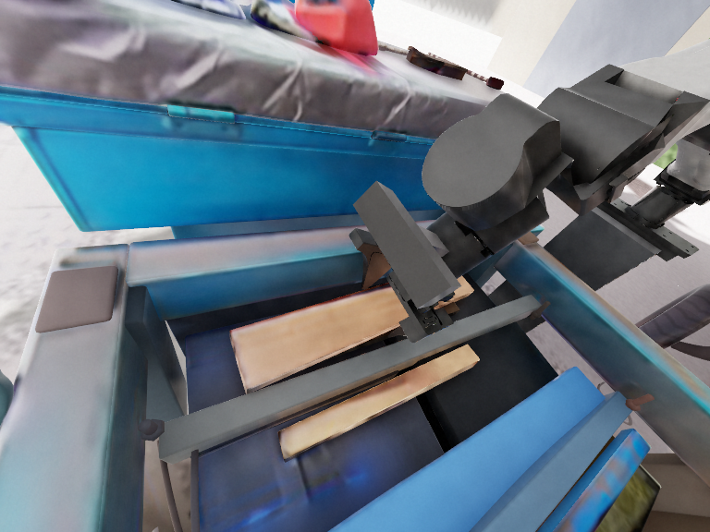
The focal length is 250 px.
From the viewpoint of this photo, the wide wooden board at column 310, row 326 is 284 millimeters away.
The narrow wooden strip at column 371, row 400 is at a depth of 266 millimeters.
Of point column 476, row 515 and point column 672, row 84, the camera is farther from point column 476, row 515.
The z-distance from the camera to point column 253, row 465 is 226 millimeters.
